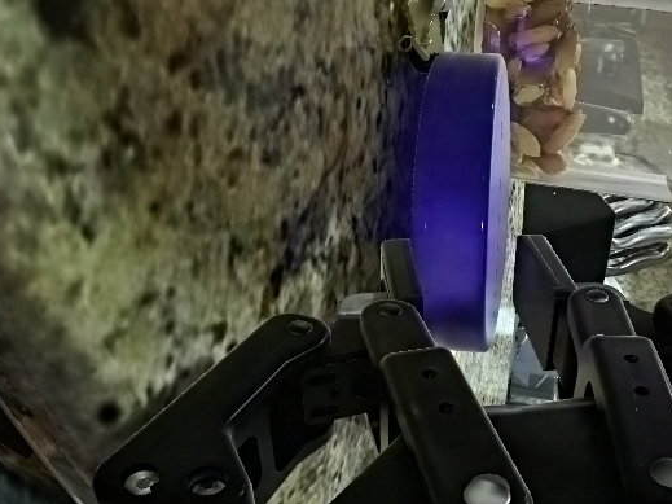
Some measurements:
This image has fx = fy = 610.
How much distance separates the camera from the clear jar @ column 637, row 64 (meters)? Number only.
0.256
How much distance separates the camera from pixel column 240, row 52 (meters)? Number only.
0.116
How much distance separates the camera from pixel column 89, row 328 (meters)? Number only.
0.092
